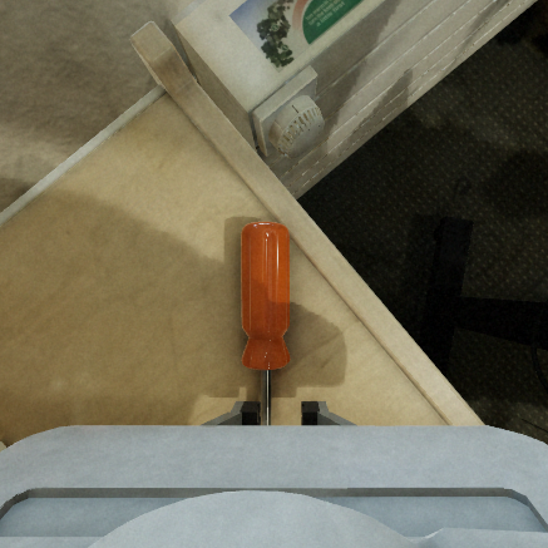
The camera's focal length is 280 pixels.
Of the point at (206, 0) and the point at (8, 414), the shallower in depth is the point at (8, 414).
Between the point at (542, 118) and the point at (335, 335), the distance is 120.2 cm.
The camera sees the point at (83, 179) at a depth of 20.2 cm.
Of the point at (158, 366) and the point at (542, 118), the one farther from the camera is the point at (542, 118).
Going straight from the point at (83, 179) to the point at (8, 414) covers 16.8 cm.
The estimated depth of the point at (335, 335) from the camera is 18.7 cm.
